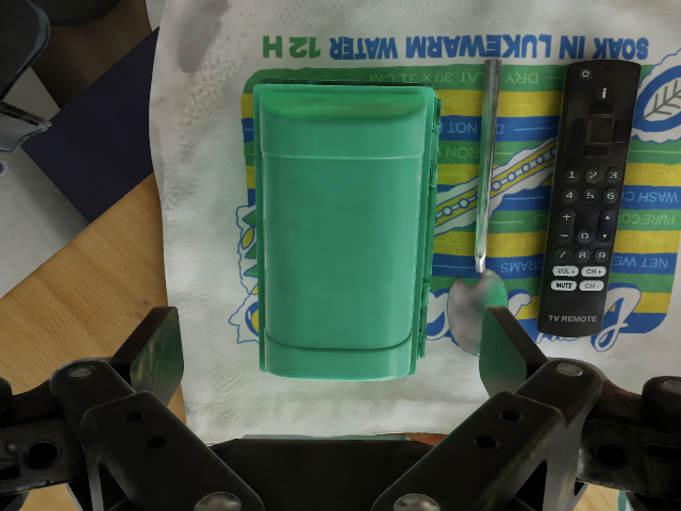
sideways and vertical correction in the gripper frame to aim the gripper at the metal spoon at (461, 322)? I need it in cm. right 7.4 cm / down 6.5 cm
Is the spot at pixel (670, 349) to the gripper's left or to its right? right
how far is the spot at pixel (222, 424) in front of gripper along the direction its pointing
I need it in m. 0.143 m
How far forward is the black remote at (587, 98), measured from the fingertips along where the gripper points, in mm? 145 mm
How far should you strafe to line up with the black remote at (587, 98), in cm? right 13.1 cm
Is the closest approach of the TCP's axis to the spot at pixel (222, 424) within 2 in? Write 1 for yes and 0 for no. 0
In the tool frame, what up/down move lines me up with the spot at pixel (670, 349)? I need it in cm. down 8.9 cm
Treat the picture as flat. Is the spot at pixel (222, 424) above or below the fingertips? below
